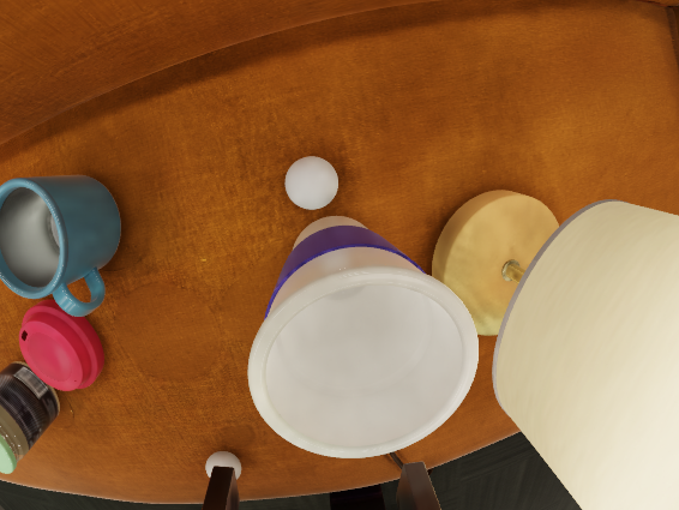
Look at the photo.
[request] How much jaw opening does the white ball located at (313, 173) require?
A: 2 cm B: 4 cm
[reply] B
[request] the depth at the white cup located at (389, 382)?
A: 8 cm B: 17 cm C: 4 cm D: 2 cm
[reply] B
